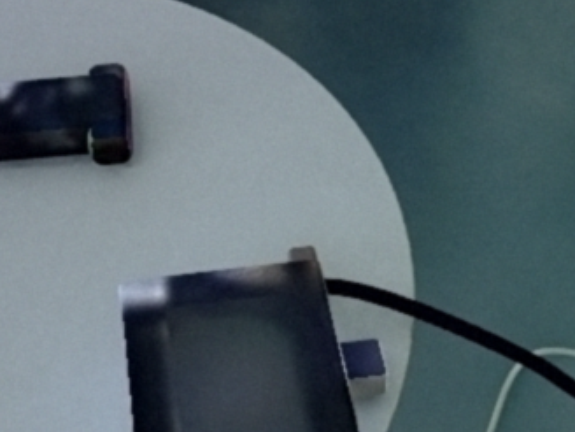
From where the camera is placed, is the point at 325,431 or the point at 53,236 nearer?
the point at 325,431

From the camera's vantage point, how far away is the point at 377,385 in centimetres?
59.6

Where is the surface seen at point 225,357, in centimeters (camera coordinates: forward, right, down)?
(56.2, -2.7, 6.1)

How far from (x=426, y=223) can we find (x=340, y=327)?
3.212ft

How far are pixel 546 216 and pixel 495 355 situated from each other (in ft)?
0.75

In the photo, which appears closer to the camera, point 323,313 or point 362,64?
point 323,313

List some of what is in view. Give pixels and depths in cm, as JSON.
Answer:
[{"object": "black gadget", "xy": [99, 122], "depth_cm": 70.2}]

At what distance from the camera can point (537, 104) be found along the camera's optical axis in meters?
1.76

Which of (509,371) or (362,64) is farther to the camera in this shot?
(362,64)

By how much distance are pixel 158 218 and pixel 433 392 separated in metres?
0.81

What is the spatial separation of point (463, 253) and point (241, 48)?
2.753ft

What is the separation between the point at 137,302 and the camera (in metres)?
0.58

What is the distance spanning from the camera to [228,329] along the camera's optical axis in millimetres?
573

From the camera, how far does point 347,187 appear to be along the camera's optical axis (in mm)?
704

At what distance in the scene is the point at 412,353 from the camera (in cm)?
147.2

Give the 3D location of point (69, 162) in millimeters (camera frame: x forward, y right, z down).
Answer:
(717, -122, -30)

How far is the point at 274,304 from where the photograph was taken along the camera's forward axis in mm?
582

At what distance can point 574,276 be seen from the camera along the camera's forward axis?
155.4 cm
